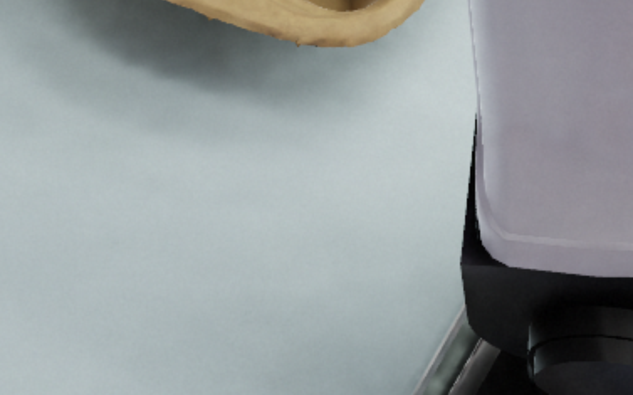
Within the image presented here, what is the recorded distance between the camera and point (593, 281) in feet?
2.633

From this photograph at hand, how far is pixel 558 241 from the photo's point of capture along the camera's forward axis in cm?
78.2

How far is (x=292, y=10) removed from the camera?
0.939 meters

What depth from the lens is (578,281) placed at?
804 mm

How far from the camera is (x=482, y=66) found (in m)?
0.722
